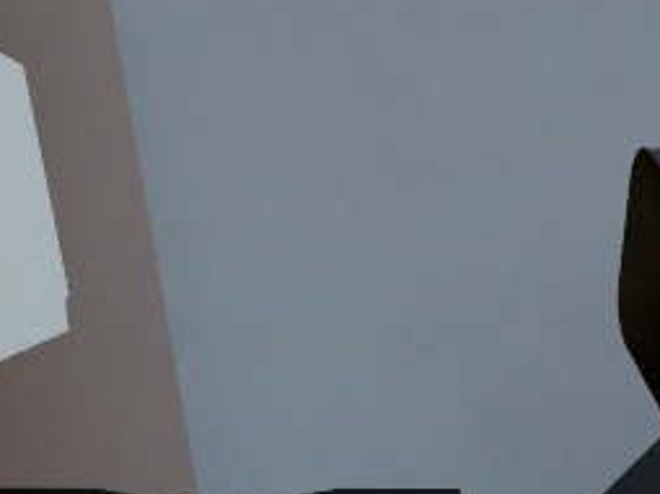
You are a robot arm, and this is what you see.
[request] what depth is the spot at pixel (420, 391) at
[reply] About 1.61 m from the camera.
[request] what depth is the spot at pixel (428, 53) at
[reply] About 1.59 m from the camera.
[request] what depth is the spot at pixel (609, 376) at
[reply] About 1.60 m from the camera.
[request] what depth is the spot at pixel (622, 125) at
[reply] About 1.59 m from the camera.
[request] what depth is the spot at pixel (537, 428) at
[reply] About 1.60 m from the camera.
